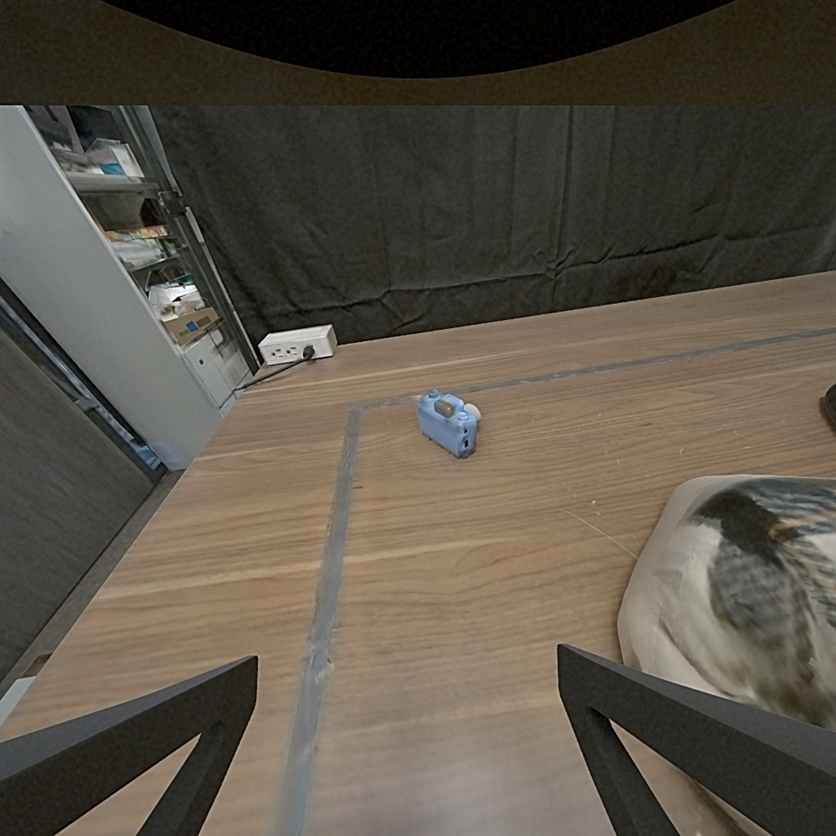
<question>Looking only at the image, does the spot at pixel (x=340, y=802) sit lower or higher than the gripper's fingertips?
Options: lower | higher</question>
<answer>lower</answer>
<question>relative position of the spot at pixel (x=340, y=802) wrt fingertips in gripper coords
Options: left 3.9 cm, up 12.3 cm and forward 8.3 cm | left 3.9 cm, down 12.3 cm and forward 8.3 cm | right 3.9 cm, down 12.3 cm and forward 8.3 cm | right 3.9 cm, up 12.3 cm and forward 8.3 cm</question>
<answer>left 3.9 cm, down 12.3 cm and forward 8.3 cm</answer>
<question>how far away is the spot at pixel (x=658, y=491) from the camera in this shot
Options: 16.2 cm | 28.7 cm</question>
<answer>28.7 cm</answer>
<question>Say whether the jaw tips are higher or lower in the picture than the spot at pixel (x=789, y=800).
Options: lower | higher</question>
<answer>higher</answer>
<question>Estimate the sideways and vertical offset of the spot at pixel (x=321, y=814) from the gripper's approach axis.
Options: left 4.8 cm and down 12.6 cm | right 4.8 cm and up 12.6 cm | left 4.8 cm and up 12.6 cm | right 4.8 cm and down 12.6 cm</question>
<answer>left 4.8 cm and down 12.6 cm</answer>
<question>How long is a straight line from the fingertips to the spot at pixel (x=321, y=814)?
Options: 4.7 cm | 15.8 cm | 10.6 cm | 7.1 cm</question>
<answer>15.8 cm</answer>
